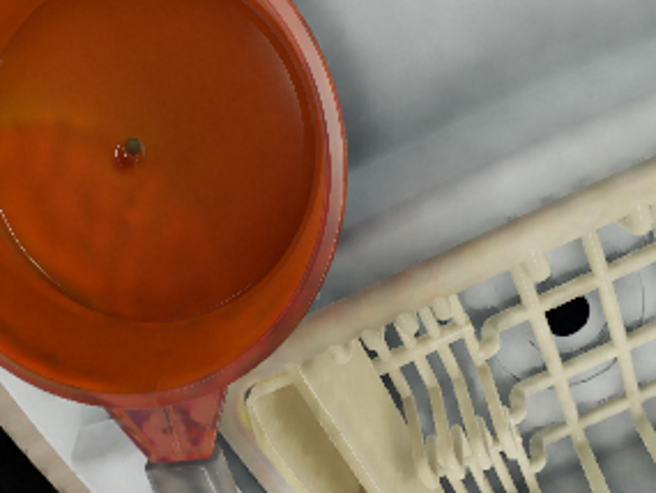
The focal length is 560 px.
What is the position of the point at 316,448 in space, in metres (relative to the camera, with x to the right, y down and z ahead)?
(-0.003, 0.056, 0.148)

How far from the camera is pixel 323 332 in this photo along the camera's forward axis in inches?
4.67

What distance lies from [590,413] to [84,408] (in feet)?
0.563

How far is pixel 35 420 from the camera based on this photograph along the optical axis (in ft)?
0.463

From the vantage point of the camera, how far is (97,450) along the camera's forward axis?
12.6 centimetres

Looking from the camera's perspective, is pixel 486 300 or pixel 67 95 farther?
pixel 486 300

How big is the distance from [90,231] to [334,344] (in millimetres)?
61

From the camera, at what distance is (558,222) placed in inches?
4.22

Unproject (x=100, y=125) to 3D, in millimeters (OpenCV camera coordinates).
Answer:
(-48, -27, 111)

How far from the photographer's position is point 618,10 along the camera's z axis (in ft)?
0.474

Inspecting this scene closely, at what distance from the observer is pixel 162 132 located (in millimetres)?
111

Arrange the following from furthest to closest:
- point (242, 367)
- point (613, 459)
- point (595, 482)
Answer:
point (613, 459) > point (595, 482) > point (242, 367)

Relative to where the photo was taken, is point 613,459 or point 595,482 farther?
point 613,459

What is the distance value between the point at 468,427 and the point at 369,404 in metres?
0.029

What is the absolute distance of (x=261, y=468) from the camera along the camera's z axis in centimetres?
13.3

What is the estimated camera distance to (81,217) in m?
0.118

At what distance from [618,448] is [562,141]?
144mm

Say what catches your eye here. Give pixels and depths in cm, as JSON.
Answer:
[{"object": "orange pan", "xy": [125, 259], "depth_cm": 12.1}, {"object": "yellow dish rack", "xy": [321, 478], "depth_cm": 14.4}]
